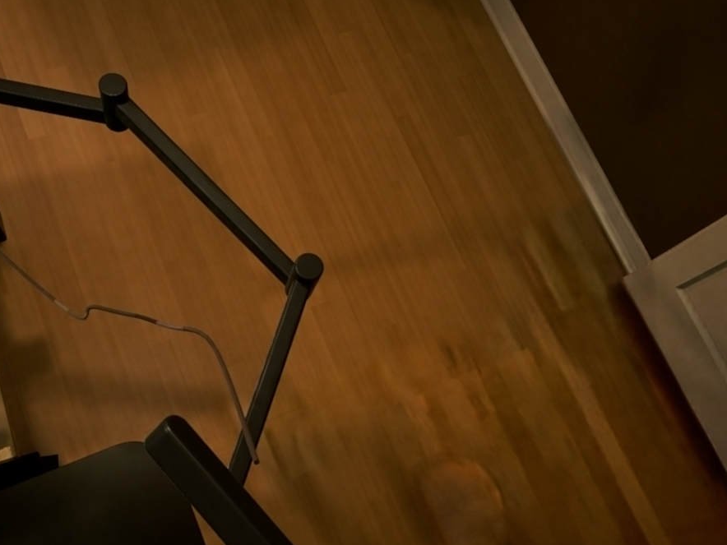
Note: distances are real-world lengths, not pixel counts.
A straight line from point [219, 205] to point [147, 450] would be 1 foot long.
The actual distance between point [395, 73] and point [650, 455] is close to 5 feet.
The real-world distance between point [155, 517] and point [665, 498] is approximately 5 feet.
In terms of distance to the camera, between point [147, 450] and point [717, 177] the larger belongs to point [717, 177].
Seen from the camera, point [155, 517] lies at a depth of 4 feet.
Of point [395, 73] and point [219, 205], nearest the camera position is point [219, 205].
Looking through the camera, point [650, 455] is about 7 feet away.
